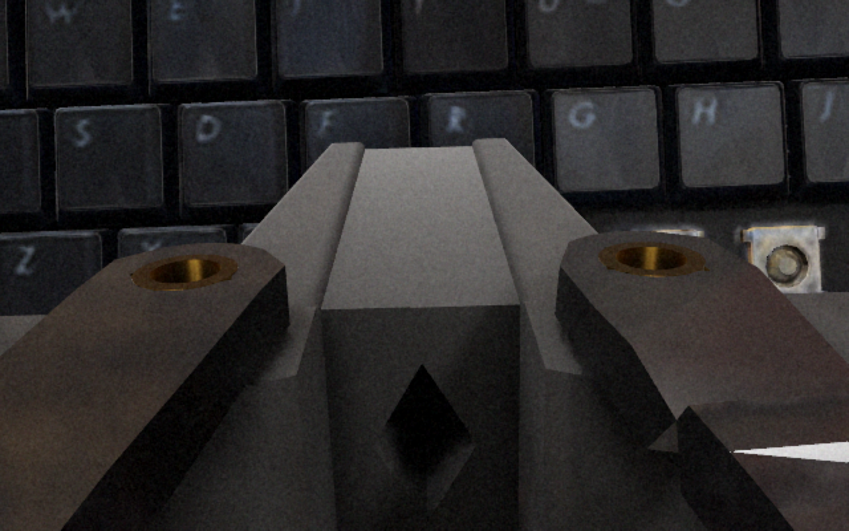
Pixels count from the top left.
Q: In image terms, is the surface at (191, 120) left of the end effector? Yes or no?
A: Yes
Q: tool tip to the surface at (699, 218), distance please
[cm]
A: About 4.6 cm
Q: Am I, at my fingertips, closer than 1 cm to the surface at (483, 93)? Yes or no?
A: No
